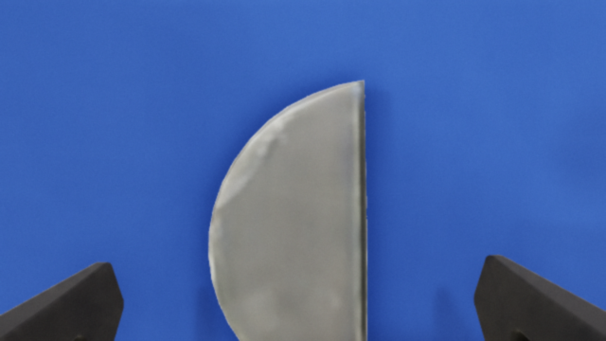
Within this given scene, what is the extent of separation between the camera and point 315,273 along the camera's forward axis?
116mm

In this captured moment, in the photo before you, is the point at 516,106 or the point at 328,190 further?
the point at 516,106

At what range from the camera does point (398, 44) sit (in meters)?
0.132

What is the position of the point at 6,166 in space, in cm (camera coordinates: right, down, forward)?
(-10.1, -0.1, 12.8)

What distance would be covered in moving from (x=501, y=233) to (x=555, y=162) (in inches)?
1.28

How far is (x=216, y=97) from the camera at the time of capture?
0.427 feet

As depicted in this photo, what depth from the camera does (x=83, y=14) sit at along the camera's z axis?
125 millimetres

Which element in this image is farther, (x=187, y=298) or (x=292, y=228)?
(x=187, y=298)

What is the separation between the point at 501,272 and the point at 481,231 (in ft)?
0.234

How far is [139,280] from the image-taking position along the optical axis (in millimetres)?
135

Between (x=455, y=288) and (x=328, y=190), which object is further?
(x=455, y=288)

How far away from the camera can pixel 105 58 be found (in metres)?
0.127

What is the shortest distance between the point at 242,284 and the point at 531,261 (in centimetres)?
10.8

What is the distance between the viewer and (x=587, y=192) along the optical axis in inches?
5.55

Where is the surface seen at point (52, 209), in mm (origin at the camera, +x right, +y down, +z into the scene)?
(-87, 14, 131)

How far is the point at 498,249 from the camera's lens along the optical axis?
14.1 cm
